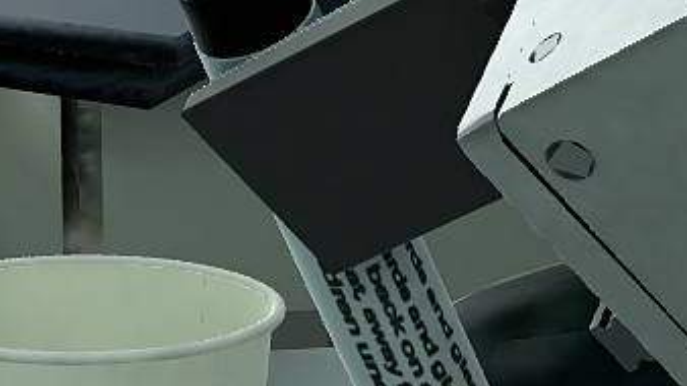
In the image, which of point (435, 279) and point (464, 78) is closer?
point (464, 78)

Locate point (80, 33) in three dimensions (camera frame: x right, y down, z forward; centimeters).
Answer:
(-6.8, -4.1, 127.6)

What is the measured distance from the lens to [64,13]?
1285mm

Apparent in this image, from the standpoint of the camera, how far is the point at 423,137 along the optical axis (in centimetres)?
61.3

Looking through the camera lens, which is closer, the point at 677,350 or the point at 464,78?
the point at 677,350

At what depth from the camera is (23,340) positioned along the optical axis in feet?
3.203

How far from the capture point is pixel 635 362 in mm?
546

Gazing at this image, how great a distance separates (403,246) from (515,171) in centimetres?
11.7

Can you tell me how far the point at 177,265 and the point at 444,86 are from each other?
372 mm

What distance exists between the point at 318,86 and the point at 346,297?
4.3cm

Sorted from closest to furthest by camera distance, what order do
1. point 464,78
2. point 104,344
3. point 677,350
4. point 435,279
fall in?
point 677,350 → point 464,78 → point 435,279 → point 104,344

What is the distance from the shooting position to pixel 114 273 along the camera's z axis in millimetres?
977

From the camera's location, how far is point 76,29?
1.276 m

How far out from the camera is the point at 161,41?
1266 mm

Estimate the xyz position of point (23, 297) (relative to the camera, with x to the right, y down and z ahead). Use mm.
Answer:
(-63, 21, 975)

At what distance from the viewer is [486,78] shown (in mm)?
538

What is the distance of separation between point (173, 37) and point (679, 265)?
738 mm

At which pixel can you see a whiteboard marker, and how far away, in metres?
(409, 319), 0.650 metres
